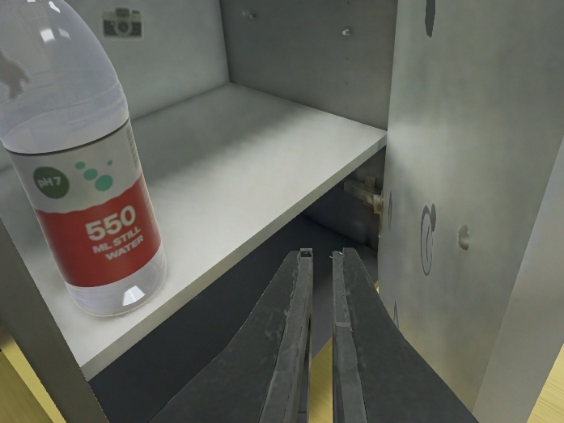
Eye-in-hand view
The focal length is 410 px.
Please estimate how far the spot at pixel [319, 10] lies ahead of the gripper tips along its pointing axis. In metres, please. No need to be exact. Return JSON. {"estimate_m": 0.43}
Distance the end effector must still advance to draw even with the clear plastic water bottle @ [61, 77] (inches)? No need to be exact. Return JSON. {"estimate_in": 4}
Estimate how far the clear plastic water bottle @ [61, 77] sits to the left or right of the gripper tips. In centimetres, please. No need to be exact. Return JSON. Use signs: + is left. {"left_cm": 13}
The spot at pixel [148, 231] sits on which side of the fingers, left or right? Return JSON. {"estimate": "left"}
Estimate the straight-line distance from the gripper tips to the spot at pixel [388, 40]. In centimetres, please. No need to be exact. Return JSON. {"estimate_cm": 38}
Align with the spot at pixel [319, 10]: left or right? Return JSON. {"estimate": "left"}
